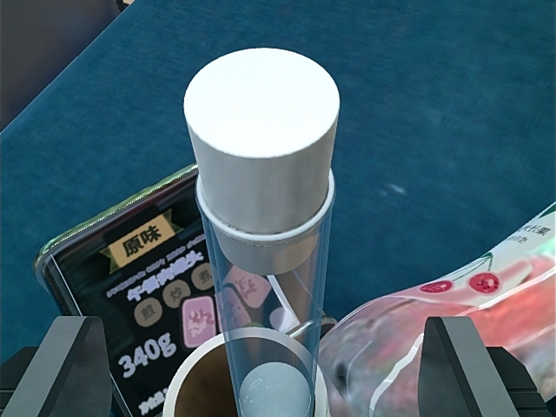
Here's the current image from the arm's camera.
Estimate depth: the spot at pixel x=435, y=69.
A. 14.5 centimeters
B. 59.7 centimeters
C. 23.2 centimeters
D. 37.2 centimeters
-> D.
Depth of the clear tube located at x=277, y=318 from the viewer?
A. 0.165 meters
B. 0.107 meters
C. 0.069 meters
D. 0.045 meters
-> B.
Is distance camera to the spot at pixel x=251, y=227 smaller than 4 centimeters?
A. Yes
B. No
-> B.
